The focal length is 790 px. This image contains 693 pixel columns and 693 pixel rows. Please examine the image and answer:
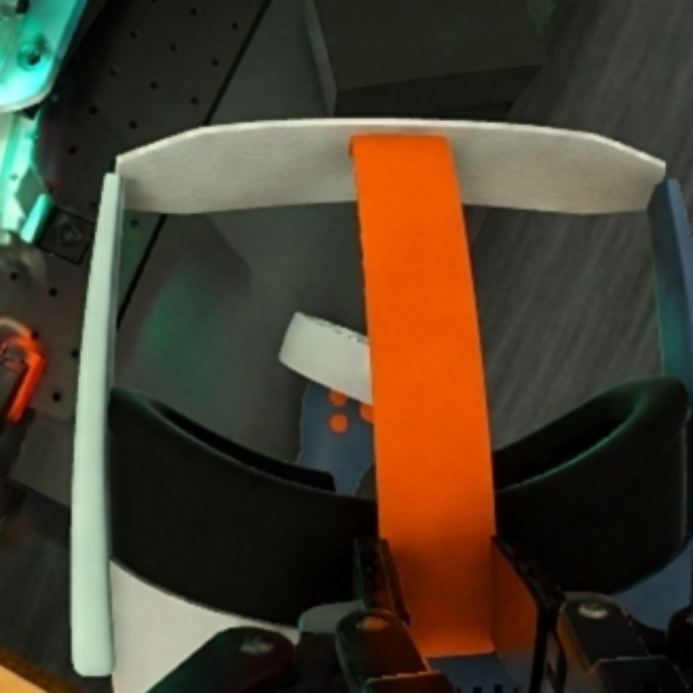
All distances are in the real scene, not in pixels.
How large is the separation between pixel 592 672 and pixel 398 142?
0.141 metres

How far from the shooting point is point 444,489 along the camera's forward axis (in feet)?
0.538

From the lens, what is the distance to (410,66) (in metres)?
0.382

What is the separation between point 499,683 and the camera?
168 mm

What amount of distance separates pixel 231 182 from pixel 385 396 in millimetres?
79

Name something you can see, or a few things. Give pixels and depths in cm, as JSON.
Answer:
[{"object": "dark box", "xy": [358, 24], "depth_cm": 38.2}]

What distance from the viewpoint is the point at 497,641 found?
6.00 inches

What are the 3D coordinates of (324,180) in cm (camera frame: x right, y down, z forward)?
(-0.6, -4.7, 22.0)

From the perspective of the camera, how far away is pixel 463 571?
159mm

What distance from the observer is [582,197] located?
8.64 inches

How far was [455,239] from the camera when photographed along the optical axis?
186 mm

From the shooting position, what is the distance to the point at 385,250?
18.3 centimetres

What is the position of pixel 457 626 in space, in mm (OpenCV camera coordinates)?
(24, 58, 157)

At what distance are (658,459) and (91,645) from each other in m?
0.148

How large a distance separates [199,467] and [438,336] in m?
0.060
